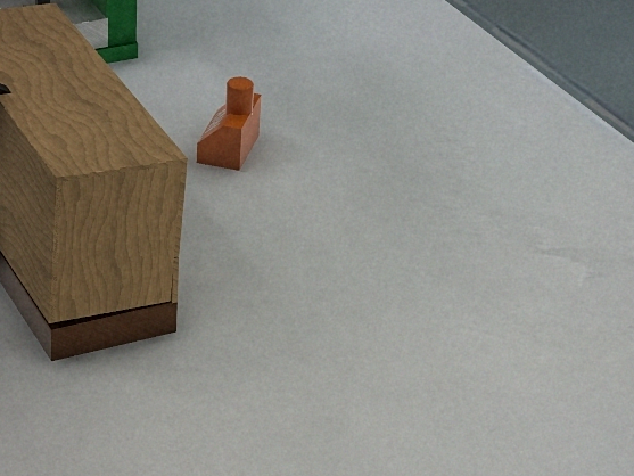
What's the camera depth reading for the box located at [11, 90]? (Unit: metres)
0.917 meters
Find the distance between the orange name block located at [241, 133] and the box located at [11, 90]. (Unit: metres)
0.165 meters
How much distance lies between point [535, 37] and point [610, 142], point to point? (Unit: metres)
1.672 meters
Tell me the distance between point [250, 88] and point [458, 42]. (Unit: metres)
0.198 meters
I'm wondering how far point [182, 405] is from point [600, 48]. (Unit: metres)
1.944 meters
